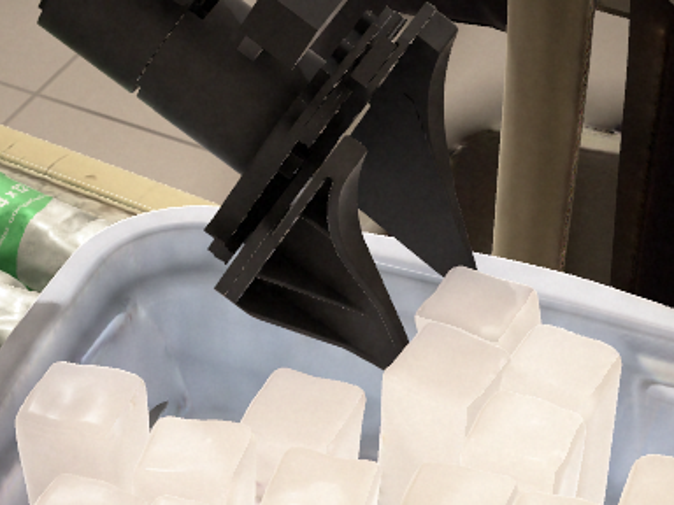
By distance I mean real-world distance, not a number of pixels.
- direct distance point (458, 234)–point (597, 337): 0.09 m
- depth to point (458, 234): 1.31 m
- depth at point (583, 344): 1.26 m
